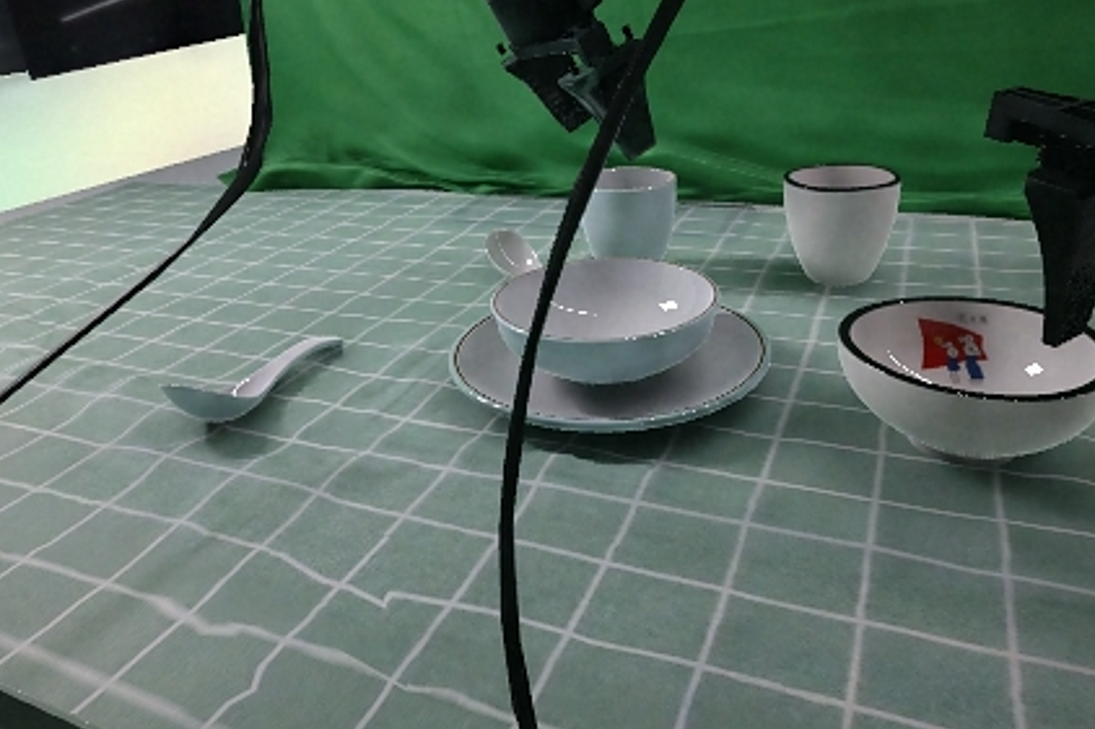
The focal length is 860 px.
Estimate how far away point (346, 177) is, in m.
0.98
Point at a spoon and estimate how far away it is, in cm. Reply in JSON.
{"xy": [211, 408], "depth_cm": 44.7}
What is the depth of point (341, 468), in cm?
41.1
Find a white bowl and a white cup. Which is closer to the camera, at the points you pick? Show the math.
White bowl: at (997, 398), depth ≈ 33.8 cm
White cup: at (860, 195), depth ≈ 55.5 cm
Comparison: 33.8 < 55.5
Closer to the camera: white bowl
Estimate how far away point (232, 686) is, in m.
0.29
